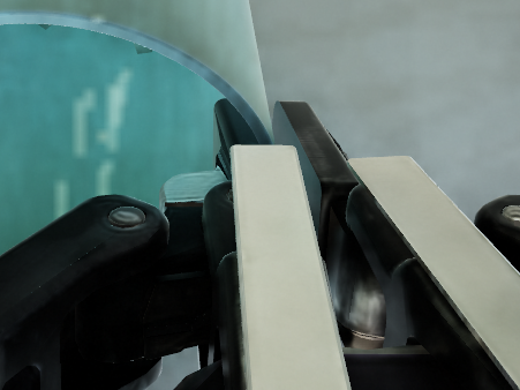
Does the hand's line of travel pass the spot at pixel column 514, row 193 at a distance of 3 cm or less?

no

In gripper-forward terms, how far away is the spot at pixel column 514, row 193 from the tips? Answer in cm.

1.2 cm

